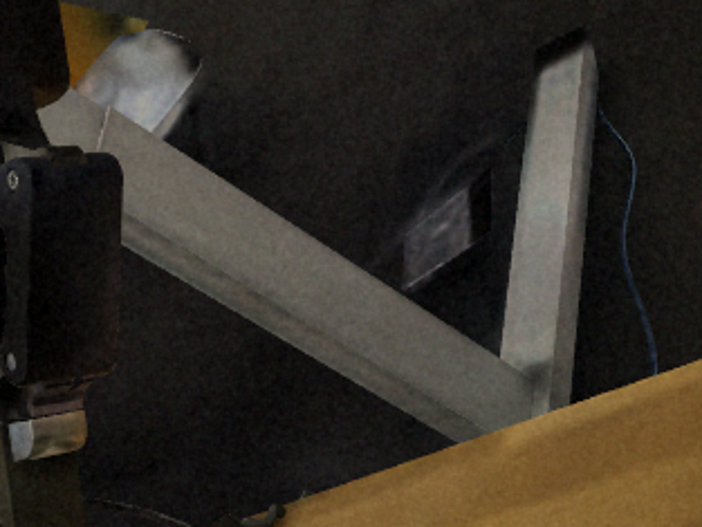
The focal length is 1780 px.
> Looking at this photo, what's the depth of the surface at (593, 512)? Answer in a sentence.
That's 0.60 m.
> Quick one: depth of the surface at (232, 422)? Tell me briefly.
Depth: 2.26 m.
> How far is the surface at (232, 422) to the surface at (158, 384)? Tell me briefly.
Best guess: 0.22 m.
